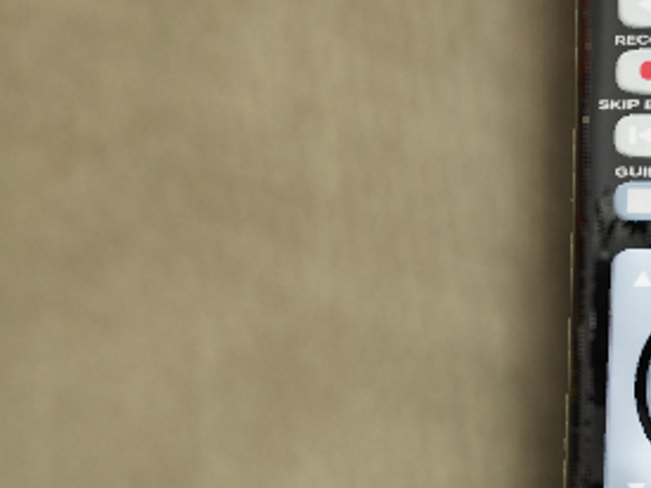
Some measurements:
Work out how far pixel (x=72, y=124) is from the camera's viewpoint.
11 in

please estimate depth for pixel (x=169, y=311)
11 in

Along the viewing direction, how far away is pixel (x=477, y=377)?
11 in

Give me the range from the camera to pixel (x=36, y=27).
11 in

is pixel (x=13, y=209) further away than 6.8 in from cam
Yes

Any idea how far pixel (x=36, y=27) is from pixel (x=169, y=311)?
2 in

